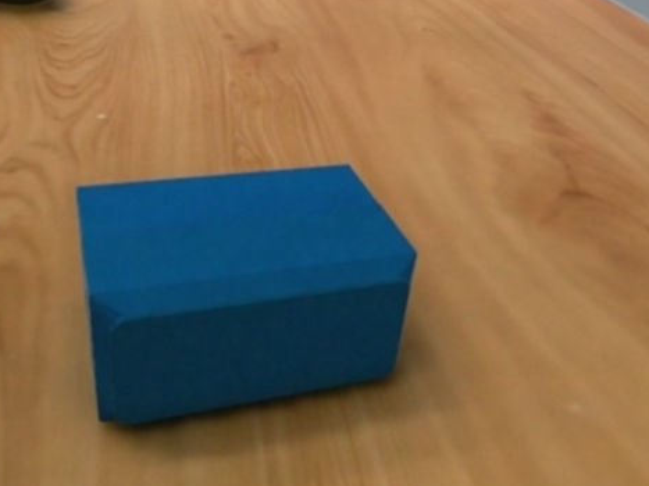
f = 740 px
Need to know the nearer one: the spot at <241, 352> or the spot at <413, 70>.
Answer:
Looks like the spot at <241, 352>.
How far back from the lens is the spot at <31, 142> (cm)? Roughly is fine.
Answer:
24 cm.
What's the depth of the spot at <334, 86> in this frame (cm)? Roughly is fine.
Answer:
The depth is 30 cm.
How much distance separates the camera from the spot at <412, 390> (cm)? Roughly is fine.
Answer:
16 cm, roughly.
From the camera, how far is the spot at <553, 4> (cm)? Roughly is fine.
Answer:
Approximately 45 cm.
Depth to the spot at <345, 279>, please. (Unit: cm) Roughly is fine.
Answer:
It's about 14 cm away.
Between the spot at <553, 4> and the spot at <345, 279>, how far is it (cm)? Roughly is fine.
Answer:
Straight line: 37 cm.
